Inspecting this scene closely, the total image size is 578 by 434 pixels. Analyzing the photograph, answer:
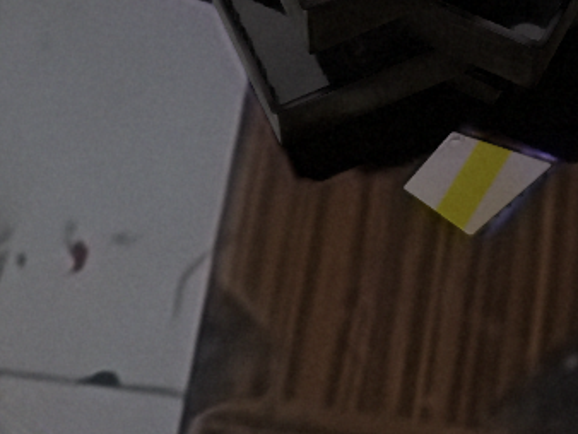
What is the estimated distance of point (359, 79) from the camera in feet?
4.538

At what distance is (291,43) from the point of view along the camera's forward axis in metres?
1.480

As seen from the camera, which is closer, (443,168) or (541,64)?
(541,64)

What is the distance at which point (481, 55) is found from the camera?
135.6 centimetres

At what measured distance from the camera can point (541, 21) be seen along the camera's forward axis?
1386mm

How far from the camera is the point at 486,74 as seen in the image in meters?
1.521

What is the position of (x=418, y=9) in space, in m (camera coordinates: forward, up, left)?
(1.345, 0.151, -0.093)

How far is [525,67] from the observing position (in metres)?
1.339

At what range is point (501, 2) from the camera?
1.395m

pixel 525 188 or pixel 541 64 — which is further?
pixel 525 188

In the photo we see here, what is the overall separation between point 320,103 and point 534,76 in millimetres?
164

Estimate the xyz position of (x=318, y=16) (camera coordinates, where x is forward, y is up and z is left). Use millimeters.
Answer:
(1266, 138, -20)

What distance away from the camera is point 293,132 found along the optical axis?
4.673 feet

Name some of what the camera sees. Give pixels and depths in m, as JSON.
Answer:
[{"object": "small flat packaging", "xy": [455, 183], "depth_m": 1.485}]

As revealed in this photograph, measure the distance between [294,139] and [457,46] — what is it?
0.154 metres

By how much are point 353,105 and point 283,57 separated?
0.084m

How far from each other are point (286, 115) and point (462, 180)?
0.576 ft
